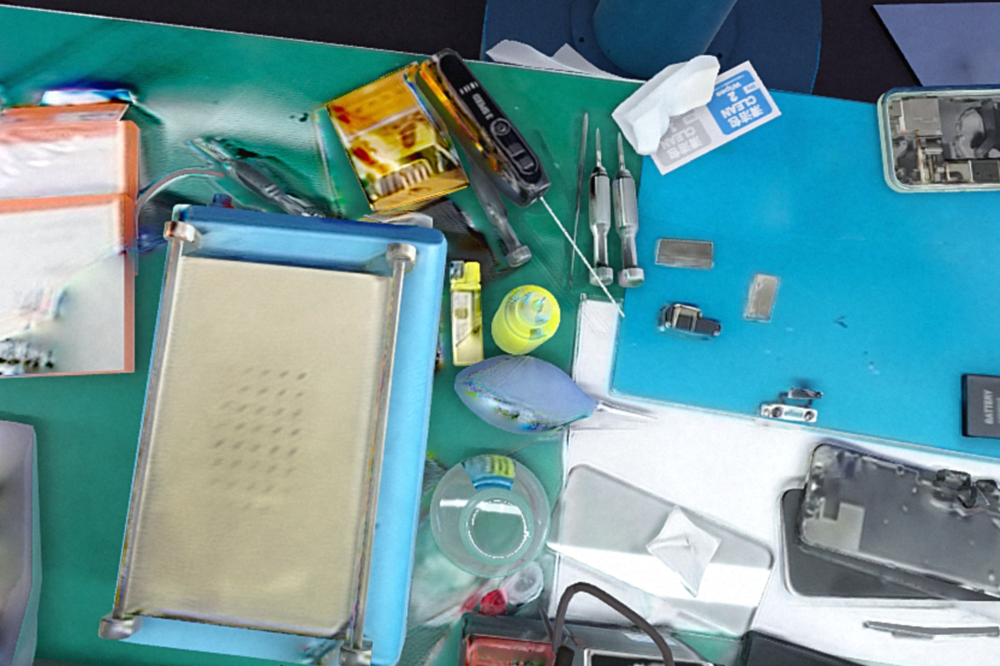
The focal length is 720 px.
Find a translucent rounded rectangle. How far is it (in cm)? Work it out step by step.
Position in the image: (583, 531)
Endpoints: (557, 502), (762, 593)
Size in pixels = √((762 - 557)² + (593 - 502)²) = 224 px
True size ≈ 14.3 cm
Depth = focal length × true size / size in pixels = 720 × 14.3 / 224 = 46.0 cm
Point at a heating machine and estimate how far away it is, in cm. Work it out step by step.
Position in the image: (308, 321)
Endpoints: (248, 656), (320, 217)
Size in pixels = √((320 - 248)² + (656 - 217)²) = 445 px
True size ≈ 24.4 cm
Depth = focal length × true size / size in pixels = 720 × 24.4 / 445 = 39.5 cm
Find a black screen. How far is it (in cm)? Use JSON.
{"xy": [826, 578], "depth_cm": 46.2}
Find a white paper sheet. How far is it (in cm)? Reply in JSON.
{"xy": [672, 464], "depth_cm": 47.8}
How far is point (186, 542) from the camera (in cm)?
37.6
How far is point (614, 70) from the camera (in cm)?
109.5
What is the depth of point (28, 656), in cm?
44.6
